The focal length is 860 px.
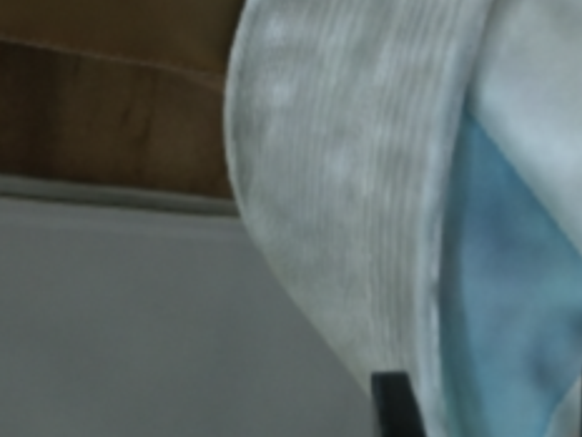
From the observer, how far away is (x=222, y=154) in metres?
1.271

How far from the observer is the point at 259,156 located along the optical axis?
40.2cm

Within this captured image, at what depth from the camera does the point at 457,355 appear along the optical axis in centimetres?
19.4

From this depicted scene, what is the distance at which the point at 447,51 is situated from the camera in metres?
0.185

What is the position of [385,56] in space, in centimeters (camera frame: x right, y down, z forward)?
(2.7, -4.6, 24.5)

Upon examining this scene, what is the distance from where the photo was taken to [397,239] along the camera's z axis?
21.0 cm

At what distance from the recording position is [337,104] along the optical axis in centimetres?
31.5

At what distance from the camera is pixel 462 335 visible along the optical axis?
186 mm

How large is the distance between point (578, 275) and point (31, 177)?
1076 mm

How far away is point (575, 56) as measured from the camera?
172mm

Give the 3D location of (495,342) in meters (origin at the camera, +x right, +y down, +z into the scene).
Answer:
(0.044, 0.027, 0.183)

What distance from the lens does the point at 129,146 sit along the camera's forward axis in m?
1.223

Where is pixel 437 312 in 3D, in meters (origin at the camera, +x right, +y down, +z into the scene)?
(0.034, 0.022, 0.195)
